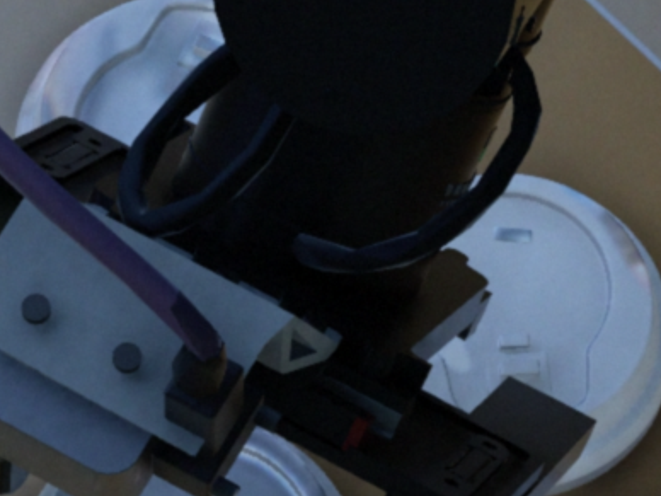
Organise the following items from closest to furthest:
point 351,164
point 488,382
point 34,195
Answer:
1. point 34,195
2. point 351,164
3. point 488,382

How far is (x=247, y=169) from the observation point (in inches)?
31.50

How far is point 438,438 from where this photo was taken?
0.855 metres

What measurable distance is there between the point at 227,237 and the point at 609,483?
16.5cm

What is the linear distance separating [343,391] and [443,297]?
0.053m

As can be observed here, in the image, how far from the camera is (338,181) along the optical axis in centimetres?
83.9

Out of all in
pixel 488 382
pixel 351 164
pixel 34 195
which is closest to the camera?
pixel 34 195

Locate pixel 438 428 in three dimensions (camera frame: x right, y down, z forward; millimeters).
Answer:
(22, 37, 861)

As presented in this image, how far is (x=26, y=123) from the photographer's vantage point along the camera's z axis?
100.3 cm

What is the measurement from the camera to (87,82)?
99.7 centimetres

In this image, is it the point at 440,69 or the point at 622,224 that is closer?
the point at 440,69

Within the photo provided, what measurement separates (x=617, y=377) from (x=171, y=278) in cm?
19.9

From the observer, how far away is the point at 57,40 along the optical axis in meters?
1.023

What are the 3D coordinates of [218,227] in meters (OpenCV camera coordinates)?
(-0.023, -0.004, 0.849)

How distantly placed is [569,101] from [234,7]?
0.272m

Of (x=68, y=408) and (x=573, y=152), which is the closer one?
(x=68, y=408)

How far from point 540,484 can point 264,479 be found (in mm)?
105

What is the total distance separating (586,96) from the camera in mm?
1023

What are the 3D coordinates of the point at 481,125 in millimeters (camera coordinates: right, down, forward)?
(31, -25, 848)

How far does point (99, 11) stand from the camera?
1.027 meters

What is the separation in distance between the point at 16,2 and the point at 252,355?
0.862ft

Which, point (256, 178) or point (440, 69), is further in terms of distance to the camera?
point (256, 178)

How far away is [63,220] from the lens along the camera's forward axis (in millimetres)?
740
